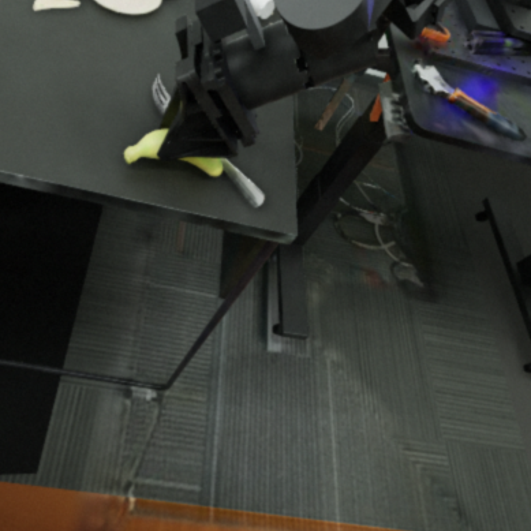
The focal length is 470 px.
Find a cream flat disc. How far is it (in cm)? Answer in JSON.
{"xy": [150, 2], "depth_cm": 60.4}
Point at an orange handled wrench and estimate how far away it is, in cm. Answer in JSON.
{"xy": [492, 120], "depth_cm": 60.9}
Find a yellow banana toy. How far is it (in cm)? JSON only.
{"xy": [141, 149], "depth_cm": 44.8}
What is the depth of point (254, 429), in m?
1.082
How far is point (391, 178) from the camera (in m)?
1.651
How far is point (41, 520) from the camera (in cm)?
88.7
